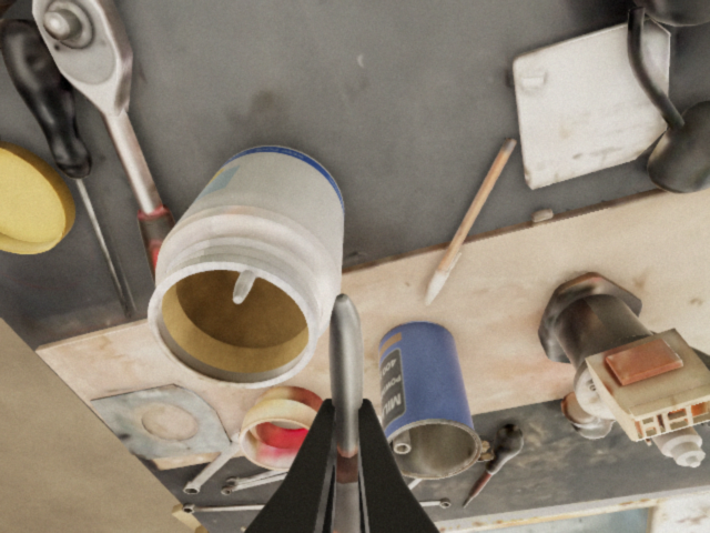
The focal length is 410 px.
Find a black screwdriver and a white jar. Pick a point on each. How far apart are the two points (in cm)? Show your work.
Black screwdriver: pixel (26, 57), depth ≈ 24.9 cm
White jar: pixel (263, 195), depth ≈ 22.4 cm
Offset in the image plane ≈ 17.3 cm
Depth offset = 24.9 - 22.4 = 2.5 cm
Straight-line distance = √(offset in the image plane² + depth offset²) = √(17.3² + 2.5²) = 17.5 cm
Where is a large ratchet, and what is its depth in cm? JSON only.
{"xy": [88, 63], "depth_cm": 25.9}
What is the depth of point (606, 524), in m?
0.894
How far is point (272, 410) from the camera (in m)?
0.397
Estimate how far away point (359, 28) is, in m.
0.266
